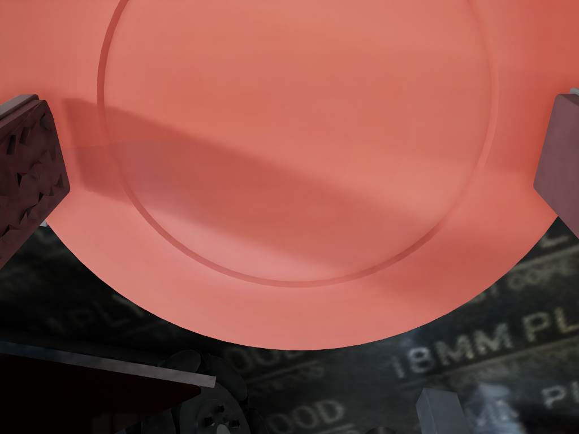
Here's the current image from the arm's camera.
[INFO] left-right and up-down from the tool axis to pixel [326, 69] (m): 0.005 to the right; 0.013 up
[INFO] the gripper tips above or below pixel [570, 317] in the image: above
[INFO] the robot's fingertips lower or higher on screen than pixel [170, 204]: higher
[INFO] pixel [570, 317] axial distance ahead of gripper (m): 0.221
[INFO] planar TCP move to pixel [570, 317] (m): 0.222 to the right; 0.237 down
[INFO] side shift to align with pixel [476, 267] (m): 0.042 to the right
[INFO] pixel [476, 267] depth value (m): 0.116
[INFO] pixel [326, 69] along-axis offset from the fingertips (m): 0.007
